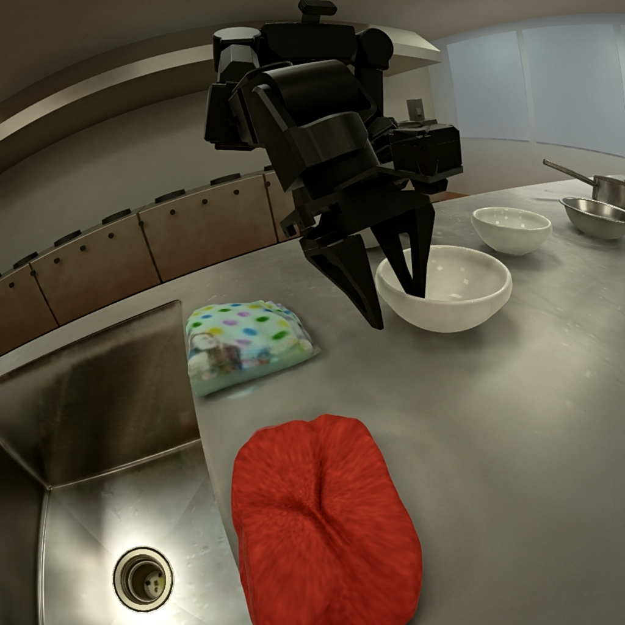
> What's the distance to the white bowl seen at (469, 286) from the camera position? Roughly is fine.
28 centimetres
> Verify: the steel bowl seen at (610, 222) has smaller depth from the camera than the colourful dotted cloth seen at (222, 328). (Y/N)
N
> Tell which is farther away: pixel (224, 75) or the red towel seen at (332, 561).
Pixel (224, 75)
> Estimate how far from the lens pixel (367, 186) is. Roughly is fine.
18 centimetres
> Please tell me the depth of pixel (556, 249) as seen from the camera. Roughly is fine.
36 centimetres
